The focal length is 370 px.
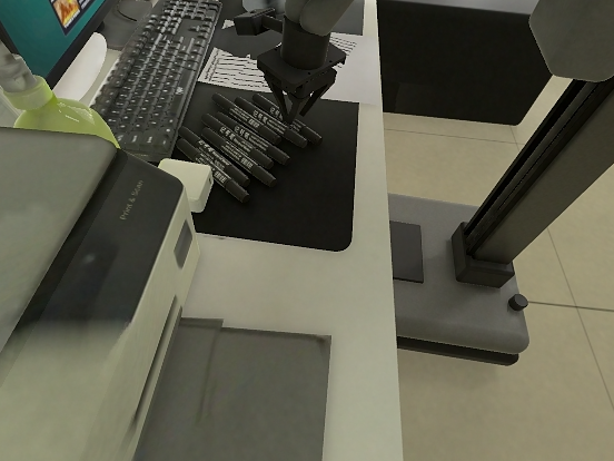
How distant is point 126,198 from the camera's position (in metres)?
0.293

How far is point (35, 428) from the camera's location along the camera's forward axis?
21.0cm

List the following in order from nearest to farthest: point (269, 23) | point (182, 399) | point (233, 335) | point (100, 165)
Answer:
1. point (100, 165)
2. point (182, 399)
3. point (233, 335)
4. point (269, 23)

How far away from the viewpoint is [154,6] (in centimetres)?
71.0

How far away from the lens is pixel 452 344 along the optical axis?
102.0 centimetres

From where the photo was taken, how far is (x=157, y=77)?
574 mm

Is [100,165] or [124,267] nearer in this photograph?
[124,267]

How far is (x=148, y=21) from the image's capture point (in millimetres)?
657

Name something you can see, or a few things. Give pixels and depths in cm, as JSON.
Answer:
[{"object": "black keyboard", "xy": [154, 60], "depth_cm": 60.0}]

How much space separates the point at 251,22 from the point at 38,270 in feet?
1.213

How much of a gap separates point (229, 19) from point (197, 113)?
11.29 inches

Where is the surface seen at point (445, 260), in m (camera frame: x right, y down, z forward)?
(0.404, 0.084, 1.096)

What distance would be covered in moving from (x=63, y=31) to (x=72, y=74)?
131 mm

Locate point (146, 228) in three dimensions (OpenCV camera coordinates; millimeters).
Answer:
(-126, -2, 293)

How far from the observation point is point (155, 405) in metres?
0.334

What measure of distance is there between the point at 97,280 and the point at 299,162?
31.9 centimetres

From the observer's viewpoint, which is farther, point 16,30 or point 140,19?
point 140,19

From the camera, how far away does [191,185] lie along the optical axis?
1.460 ft
